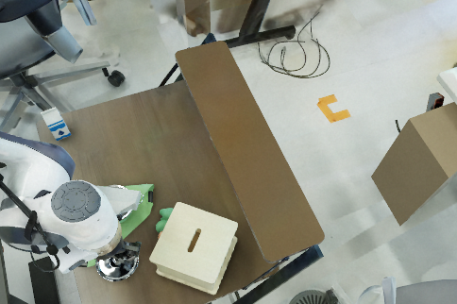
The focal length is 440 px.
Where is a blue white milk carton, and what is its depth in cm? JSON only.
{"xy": [59, 133], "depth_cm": 116.0}
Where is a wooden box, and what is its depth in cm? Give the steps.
Position in the image: (197, 258)
Edge pixels: (180, 283), (207, 211)
Size in pixels = sqrt((207 - 180)^2 + (283 - 211)^2) = 77 px
Actual size ≈ 18.3 cm
Distance = focal length * actual size / size in pixels = 440 * 18.3 / 77 = 104.6 cm
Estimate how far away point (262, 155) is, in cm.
107.9
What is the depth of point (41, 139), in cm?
117.9
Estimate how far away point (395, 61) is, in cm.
236.7
